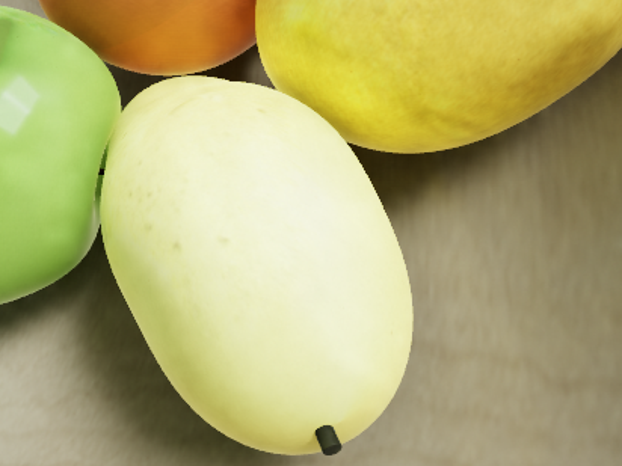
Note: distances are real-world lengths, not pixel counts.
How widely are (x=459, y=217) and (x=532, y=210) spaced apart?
0.048ft

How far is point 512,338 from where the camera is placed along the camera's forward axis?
0.409ft

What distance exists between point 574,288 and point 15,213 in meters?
0.114

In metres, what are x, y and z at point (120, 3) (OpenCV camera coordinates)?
(-0.048, -0.058, 0.121)

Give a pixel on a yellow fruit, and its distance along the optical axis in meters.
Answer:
(494,29), 0.099 meters

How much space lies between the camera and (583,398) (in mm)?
111

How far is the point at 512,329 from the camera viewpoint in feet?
0.412

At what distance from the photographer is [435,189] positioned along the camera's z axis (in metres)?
0.150

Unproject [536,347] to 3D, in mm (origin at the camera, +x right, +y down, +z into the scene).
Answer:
(38, 20, 121)

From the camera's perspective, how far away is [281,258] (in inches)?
3.30

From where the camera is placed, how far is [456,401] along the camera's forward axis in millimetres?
122

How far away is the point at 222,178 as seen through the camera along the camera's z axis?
0.088 m

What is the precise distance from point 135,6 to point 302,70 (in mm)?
48

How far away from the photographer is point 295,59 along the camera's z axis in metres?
0.110
